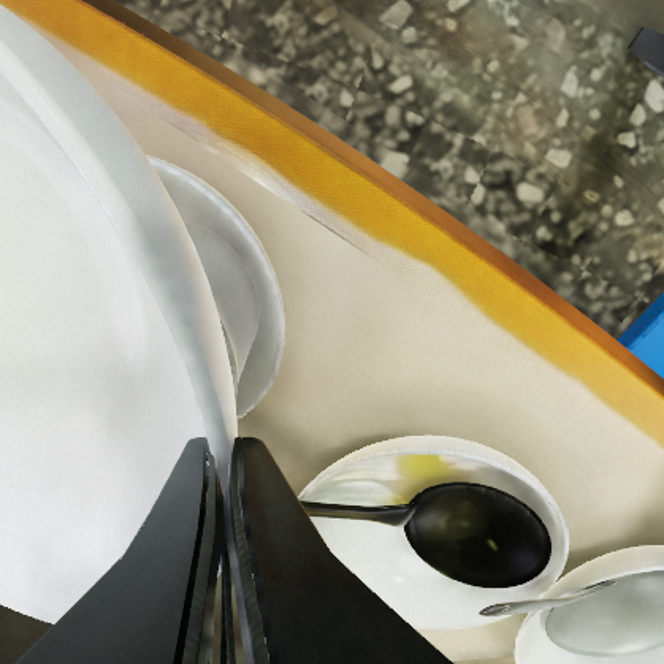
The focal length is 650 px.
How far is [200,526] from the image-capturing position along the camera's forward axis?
2.72 inches

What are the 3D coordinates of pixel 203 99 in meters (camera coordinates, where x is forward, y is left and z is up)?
(0.313, 0.064, 0.119)

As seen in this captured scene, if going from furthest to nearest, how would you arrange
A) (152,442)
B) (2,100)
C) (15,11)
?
(15,11)
(152,442)
(2,100)

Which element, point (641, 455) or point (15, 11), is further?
point (641, 455)

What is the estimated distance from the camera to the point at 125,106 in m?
0.322

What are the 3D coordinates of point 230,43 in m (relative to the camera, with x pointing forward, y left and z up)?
(0.881, 0.140, 0.421)

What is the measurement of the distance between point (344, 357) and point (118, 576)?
1.068 feet

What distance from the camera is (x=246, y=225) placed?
291mm

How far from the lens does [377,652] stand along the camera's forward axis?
0.049 meters

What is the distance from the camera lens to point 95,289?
0.143 m

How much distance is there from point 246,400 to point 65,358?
19.3cm

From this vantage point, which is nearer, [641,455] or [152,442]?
[152,442]

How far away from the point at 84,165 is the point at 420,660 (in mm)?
61

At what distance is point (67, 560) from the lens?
157mm

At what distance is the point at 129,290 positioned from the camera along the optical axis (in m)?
0.137

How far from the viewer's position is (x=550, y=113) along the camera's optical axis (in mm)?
854

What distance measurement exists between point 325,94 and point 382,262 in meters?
0.635
